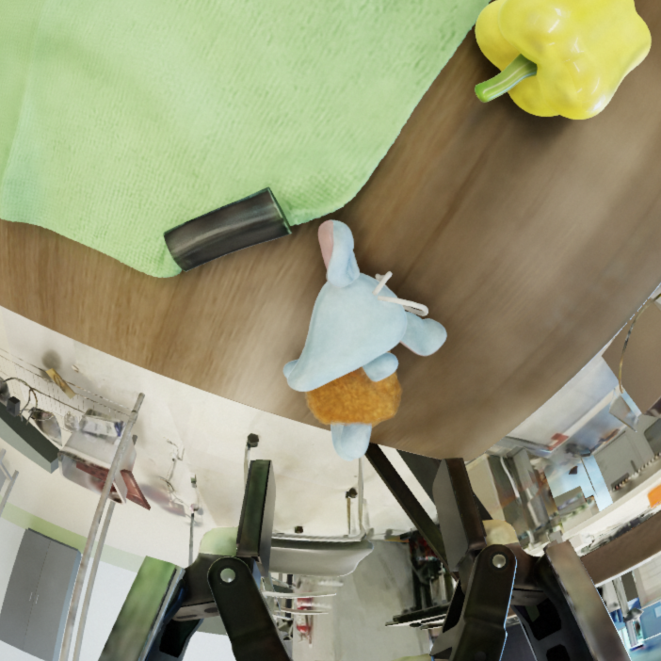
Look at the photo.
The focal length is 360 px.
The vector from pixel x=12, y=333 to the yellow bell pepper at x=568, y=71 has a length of 169.7 centimeters.
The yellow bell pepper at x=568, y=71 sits 6.4 centimeters from the camera.
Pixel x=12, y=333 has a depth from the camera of 107.0 centimeters.
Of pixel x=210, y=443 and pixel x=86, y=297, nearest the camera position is pixel x=86, y=297.
